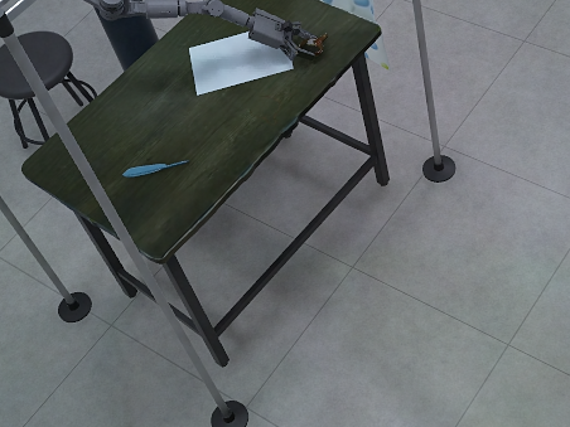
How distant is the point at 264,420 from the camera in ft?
10.413

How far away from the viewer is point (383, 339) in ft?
10.672

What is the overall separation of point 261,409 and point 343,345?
0.332m

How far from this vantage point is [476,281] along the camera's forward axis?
330.8 cm

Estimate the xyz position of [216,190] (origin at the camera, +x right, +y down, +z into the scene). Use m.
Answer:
(-0.188, -0.062, 2.791)

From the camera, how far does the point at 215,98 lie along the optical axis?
300.2 centimetres

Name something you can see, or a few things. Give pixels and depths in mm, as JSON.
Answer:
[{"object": "white blank paper sheet", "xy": [246, 62], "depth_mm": 3065}]

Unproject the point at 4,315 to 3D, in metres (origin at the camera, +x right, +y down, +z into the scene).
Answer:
(-0.984, 0.358, 3.626)

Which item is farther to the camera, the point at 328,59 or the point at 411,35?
the point at 411,35

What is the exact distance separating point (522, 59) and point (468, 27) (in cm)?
28.8

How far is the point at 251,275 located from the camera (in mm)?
3509

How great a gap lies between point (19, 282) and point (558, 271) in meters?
1.894

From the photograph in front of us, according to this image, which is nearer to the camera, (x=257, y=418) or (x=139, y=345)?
(x=257, y=418)

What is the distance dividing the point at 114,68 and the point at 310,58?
151.7 cm

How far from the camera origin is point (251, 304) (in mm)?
3439

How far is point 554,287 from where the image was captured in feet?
10.608

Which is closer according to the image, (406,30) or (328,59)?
(328,59)

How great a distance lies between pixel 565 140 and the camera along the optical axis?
3574 mm
